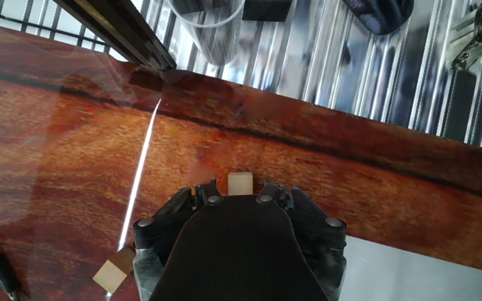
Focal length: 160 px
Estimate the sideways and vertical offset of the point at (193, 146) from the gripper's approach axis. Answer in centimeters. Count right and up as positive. [-6.5, +4.2]
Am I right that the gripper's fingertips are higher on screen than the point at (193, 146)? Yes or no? no
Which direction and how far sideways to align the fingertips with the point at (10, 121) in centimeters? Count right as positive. -32.0
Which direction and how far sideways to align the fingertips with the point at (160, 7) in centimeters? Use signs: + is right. -11.5
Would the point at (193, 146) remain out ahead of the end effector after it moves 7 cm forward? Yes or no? no
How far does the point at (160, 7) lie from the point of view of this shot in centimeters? 22.8
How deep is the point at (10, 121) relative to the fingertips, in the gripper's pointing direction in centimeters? 3.6
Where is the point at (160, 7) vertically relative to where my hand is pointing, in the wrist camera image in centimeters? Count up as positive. +23.6
